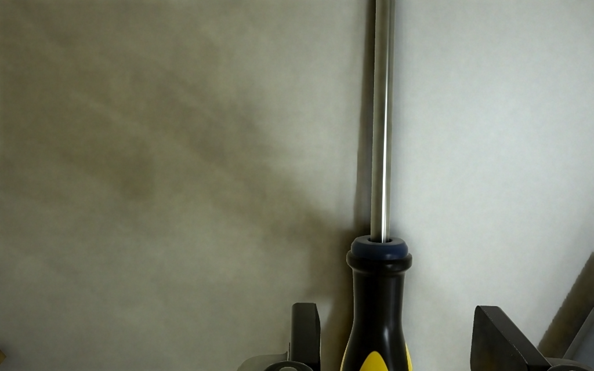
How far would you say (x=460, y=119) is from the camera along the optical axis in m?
0.201

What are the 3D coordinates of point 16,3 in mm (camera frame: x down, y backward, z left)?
(-63, -193, 97)

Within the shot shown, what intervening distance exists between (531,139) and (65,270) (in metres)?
0.180

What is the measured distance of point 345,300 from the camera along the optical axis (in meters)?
0.215

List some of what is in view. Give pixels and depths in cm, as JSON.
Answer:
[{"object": "yellow black screwdriver", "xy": [379, 265], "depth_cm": 18.8}]

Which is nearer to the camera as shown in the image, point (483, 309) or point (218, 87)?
point (483, 309)

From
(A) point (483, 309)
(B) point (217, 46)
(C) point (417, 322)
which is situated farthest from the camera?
(C) point (417, 322)

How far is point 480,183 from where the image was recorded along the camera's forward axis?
0.206 m

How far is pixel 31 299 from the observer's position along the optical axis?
8.46 inches

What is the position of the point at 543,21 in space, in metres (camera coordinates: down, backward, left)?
(-0.057, -0.195, -0.086)

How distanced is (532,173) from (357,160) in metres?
0.065

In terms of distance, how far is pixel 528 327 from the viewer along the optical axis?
0.712ft

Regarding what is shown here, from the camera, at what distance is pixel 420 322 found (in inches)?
8.53

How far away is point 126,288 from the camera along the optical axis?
214 millimetres

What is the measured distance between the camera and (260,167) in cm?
20.5

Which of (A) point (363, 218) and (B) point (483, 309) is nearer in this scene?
(B) point (483, 309)

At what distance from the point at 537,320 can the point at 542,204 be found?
4.6cm

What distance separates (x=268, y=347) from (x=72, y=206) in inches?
3.63
